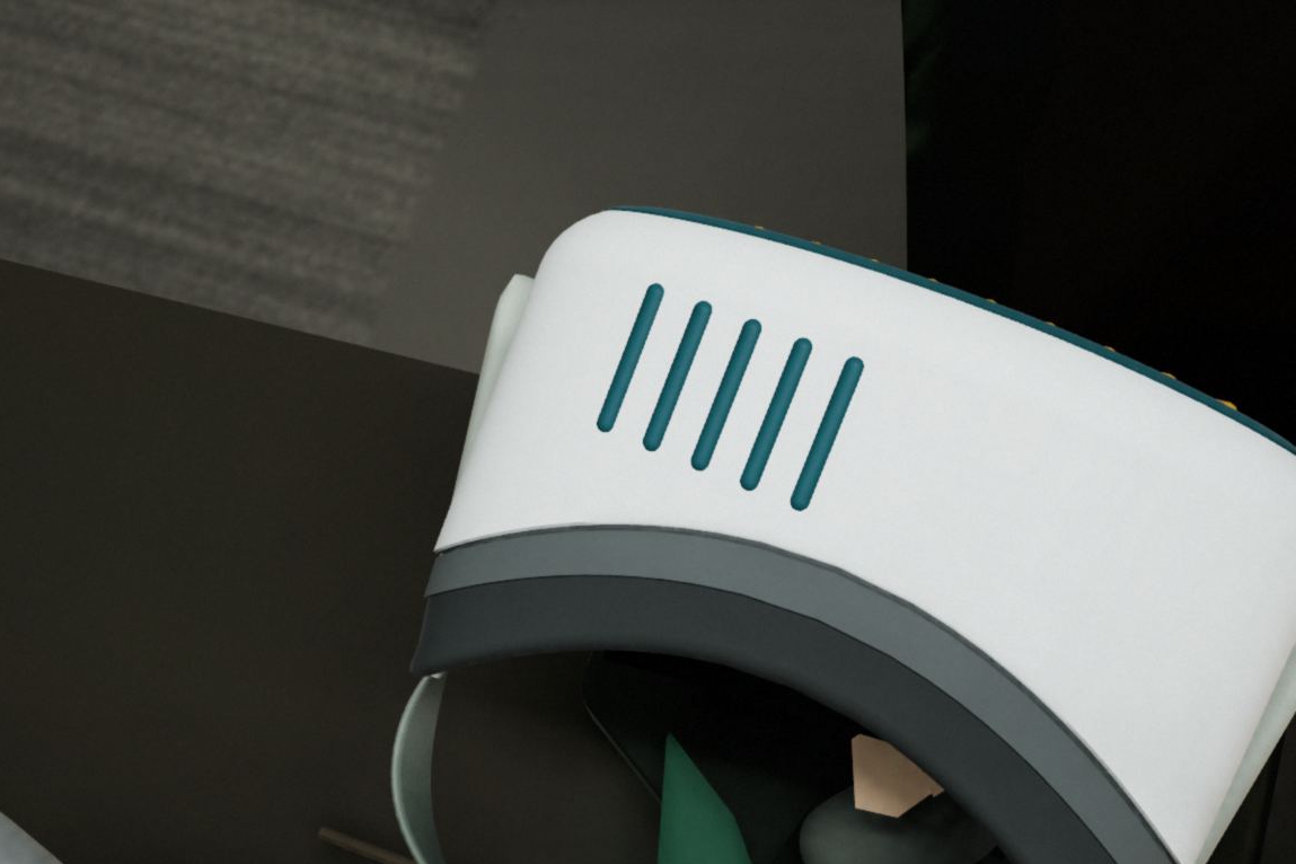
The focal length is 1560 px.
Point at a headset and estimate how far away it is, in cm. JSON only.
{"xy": [695, 508], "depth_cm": 32.1}
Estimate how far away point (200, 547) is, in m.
0.577
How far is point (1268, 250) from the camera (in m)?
0.941
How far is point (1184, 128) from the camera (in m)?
0.803
